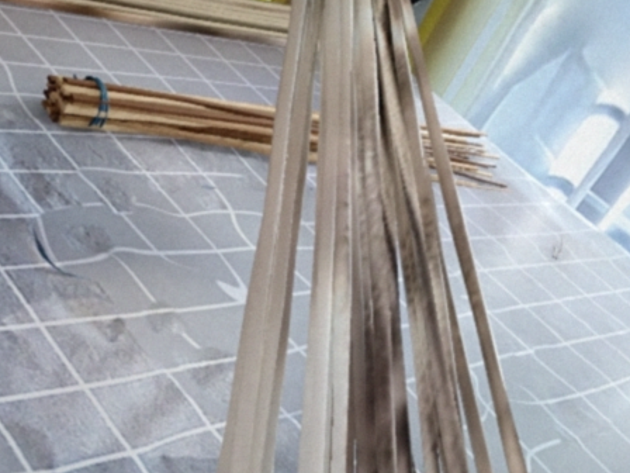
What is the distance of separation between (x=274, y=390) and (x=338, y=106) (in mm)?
92

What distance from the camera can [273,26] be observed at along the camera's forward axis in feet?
3.441

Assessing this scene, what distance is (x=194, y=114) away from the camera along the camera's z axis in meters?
0.743

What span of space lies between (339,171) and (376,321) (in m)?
0.051

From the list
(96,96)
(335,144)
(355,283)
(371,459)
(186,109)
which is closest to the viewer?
(371,459)

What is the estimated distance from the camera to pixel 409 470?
0.231 meters

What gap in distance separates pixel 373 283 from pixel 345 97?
72mm

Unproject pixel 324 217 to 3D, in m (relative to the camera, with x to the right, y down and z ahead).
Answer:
(0.002, -0.005, 0.275)

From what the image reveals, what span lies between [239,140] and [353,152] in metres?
0.494

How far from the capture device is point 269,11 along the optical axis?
1076 mm

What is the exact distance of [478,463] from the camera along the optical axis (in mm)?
231

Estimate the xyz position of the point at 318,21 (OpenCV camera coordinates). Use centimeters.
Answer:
(0.1, -7.0, 36.1)

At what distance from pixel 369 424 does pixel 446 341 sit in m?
0.032

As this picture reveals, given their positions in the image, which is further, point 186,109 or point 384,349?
point 186,109

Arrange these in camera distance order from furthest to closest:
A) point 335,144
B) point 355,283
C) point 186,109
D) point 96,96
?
point 186,109 → point 96,96 → point 335,144 → point 355,283

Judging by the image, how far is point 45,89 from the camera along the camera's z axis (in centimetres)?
69.6

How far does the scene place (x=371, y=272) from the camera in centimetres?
26.4

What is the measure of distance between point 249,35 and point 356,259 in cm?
74.5

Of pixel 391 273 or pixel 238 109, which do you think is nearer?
pixel 391 273

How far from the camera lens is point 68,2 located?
0.849 m

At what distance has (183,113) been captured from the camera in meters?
0.736

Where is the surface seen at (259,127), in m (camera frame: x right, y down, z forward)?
(-0.040, -0.078, 0.787)

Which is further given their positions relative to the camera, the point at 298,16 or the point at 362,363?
the point at 298,16
